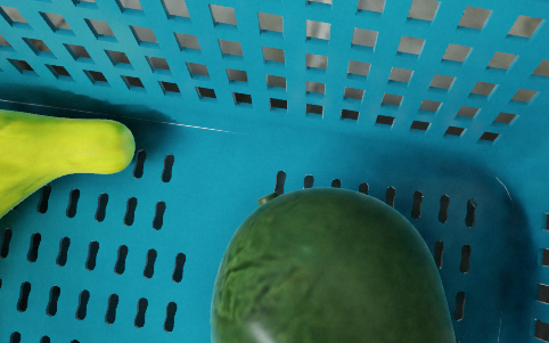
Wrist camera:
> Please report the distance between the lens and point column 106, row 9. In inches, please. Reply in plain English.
Seen from the camera, point column 106, row 9 lies at a depth of 5.1 inches.
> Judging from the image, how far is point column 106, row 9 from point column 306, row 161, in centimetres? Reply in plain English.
A straight line from point column 106, row 9 to point column 306, row 161 would be 7.5 centimetres long.
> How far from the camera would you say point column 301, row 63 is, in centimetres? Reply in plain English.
The distance between the lens and point column 301, row 63 is 13.6 centimetres.
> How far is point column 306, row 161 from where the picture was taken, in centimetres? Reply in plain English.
The distance between the lens and point column 306, row 161 is 17.7 centimetres.
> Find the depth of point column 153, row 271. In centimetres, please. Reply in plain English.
The distance from the camera to point column 153, row 271 is 18.2 centimetres.
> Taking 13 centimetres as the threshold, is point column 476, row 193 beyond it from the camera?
yes
